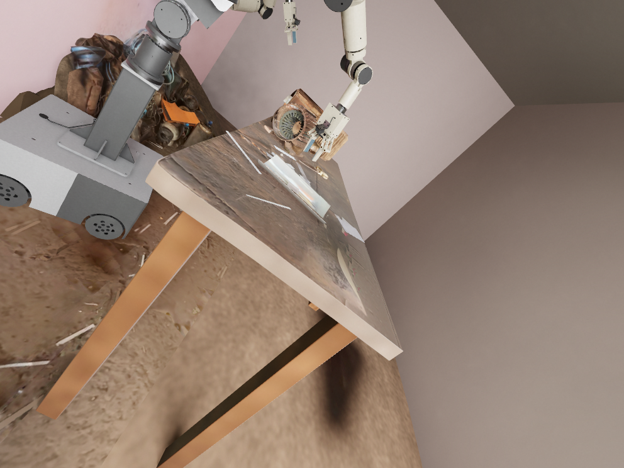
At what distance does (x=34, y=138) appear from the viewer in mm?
1031

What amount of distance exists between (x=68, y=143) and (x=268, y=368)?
1.202 meters

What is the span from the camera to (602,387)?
1.335m

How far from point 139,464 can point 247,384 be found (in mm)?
481

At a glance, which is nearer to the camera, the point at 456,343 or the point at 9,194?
the point at 9,194

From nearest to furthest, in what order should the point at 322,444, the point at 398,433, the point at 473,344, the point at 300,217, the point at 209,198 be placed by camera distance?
the point at 209,198
the point at 300,217
the point at 322,444
the point at 398,433
the point at 473,344

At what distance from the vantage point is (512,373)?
1677mm

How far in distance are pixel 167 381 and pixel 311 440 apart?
746 millimetres

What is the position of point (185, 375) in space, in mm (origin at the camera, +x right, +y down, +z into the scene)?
(-518, 579, 1132)

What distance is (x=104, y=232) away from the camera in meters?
1.244

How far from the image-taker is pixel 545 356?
1601mm

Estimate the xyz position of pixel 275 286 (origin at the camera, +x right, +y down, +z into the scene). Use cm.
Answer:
(-26.0, 37.6, 196.5)

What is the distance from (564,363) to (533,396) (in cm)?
25.0

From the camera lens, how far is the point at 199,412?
1.072 meters

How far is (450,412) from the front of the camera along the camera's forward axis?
1814 millimetres

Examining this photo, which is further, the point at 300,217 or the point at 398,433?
the point at 398,433

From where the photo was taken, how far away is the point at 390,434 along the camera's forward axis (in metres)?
1.735
